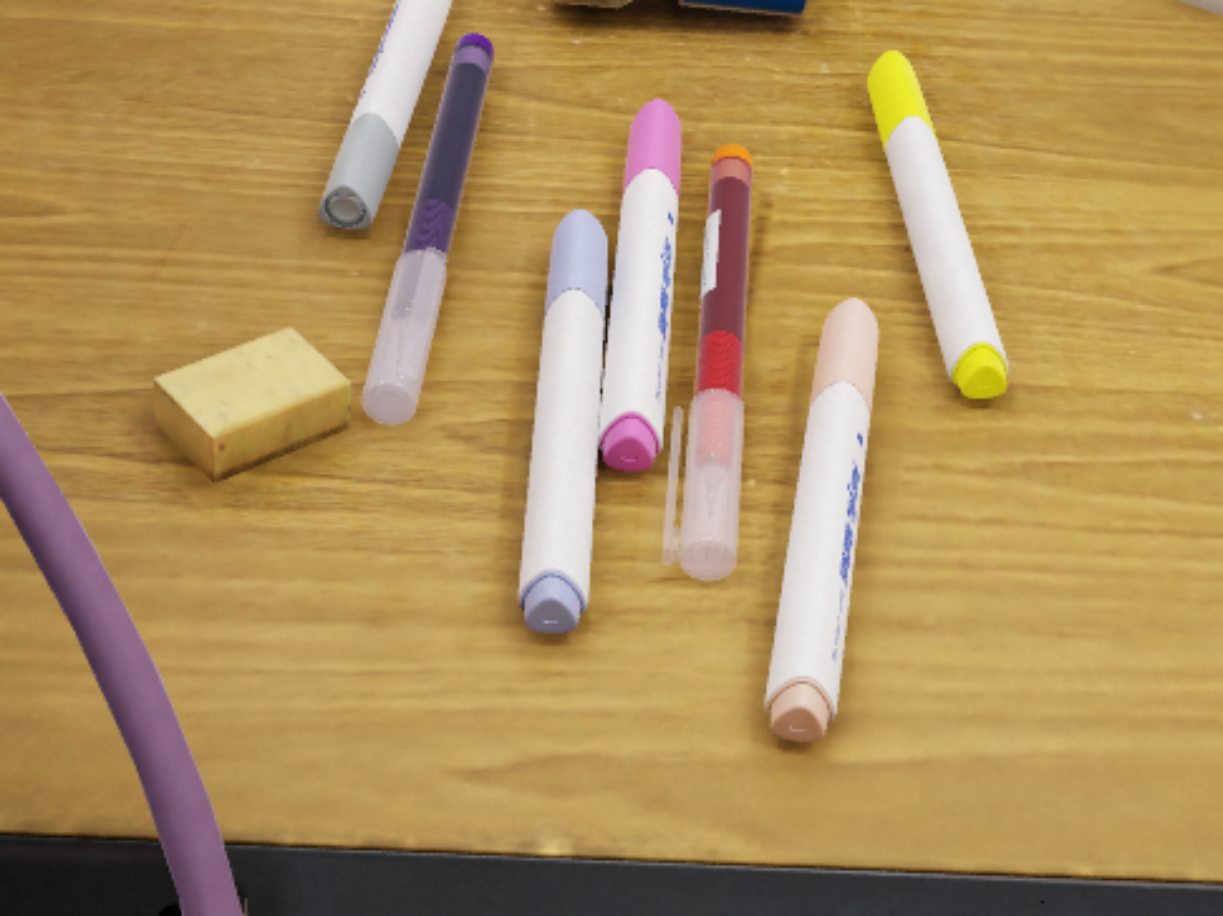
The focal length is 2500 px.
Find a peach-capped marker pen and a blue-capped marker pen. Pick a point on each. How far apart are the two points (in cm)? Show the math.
Peach-capped marker pen: at (823, 629), depth ≈ 45.8 cm
Blue-capped marker pen: at (553, 498), depth ≈ 47.6 cm
Gap across the image ≈ 5.6 cm
Depth gap = 47.6 − 45.8 = 1.8 cm
Straight-line distance = √(gap across the image² + depth gap²) = √(5.6² + 1.8²) = 5.9 cm
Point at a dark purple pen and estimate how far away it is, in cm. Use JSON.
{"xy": [440, 215], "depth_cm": 54.8}
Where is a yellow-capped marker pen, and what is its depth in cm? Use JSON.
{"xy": [926, 190], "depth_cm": 57.2}
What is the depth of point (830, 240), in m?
0.575
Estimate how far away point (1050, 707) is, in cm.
46.8
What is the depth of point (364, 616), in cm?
46.5
